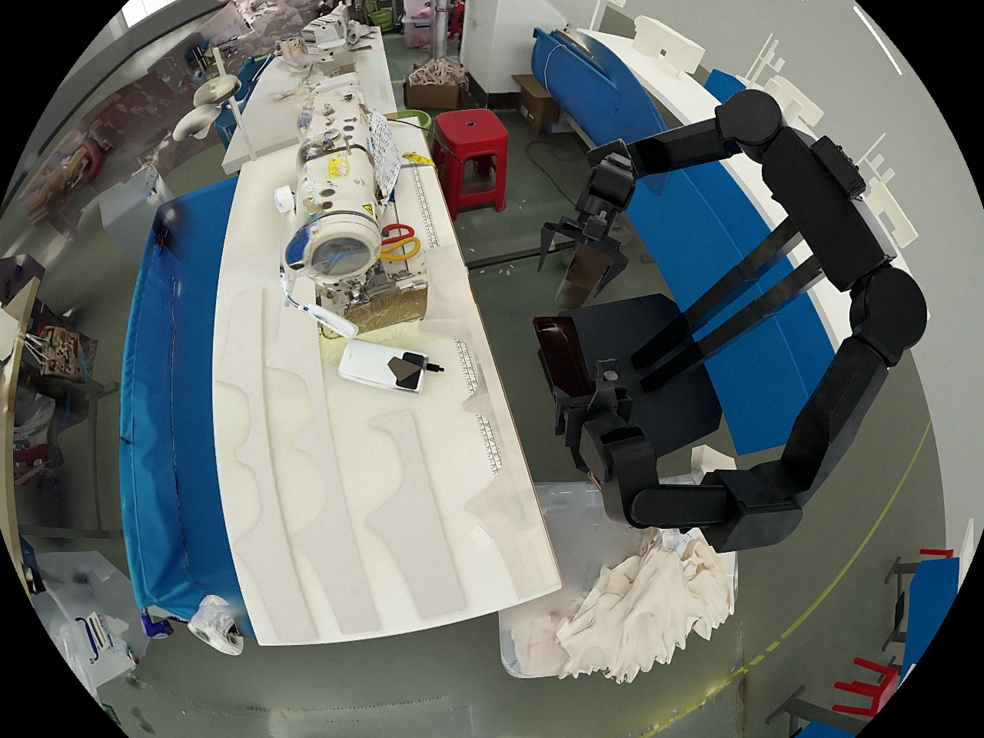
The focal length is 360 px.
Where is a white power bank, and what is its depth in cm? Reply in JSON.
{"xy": [369, 371], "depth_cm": 55.9}
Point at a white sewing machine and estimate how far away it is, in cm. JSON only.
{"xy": [326, 157], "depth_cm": 45.4}
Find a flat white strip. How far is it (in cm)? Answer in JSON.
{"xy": [444, 315], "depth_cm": 63.7}
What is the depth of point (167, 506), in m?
0.572
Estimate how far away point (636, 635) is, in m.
0.518
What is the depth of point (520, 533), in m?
0.522
